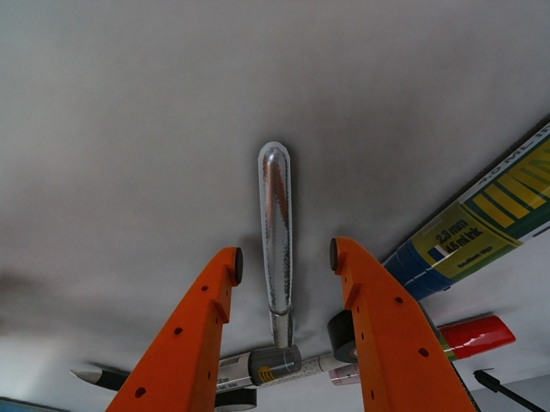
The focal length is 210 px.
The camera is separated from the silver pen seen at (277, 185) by 52 mm.
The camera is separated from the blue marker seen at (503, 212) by 56 mm.
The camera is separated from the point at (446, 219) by 67 mm.
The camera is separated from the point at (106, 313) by 107 mm.
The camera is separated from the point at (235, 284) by 64 mm.
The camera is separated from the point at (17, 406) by 204 mm.
